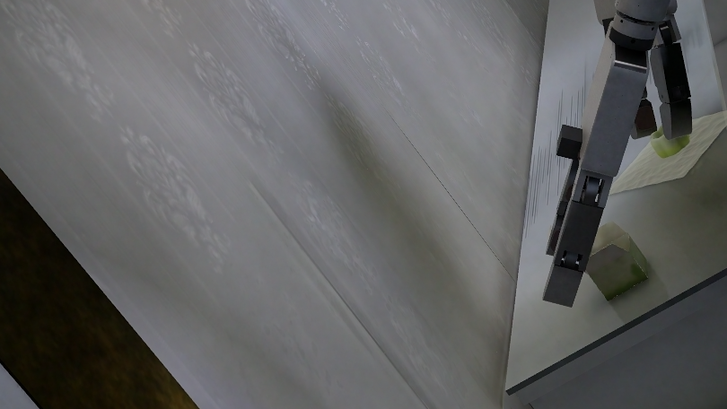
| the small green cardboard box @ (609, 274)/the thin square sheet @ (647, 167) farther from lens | the thin square sheet |
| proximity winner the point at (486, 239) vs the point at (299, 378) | the point at (299, 378) |
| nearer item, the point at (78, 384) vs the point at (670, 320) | the point at (78, 384) |
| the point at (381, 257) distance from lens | 181 cm |
